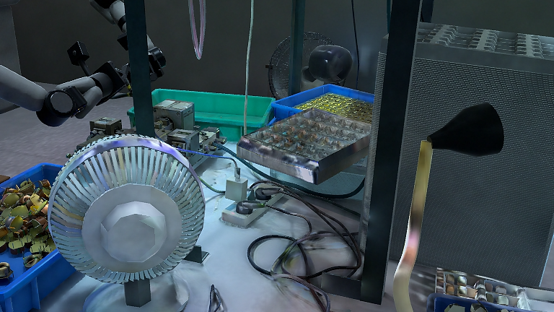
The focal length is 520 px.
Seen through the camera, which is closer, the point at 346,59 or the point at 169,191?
the point at 169,191

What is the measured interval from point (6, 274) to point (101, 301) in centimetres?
19.0

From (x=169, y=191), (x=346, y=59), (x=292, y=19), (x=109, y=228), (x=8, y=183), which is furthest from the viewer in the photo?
(x=346, y=59)

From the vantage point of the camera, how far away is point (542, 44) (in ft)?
3.187

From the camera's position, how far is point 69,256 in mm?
804

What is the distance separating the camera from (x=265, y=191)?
1209mm

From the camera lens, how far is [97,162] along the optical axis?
0.812 meters

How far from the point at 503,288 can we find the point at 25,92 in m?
0.982

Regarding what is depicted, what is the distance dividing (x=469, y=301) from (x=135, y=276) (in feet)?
1.743

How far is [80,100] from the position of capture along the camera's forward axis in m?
1.137

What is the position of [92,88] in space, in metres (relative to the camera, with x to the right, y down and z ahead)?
(-0.414, -0.151, 1.168)

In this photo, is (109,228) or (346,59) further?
(346,59)

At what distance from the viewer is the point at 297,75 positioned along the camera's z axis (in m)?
1.913

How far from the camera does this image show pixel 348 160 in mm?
1246

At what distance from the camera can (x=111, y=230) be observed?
0.751m

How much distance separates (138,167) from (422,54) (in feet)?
1.647

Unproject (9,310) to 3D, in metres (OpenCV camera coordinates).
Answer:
(-0.412, 0.239, 0.802)
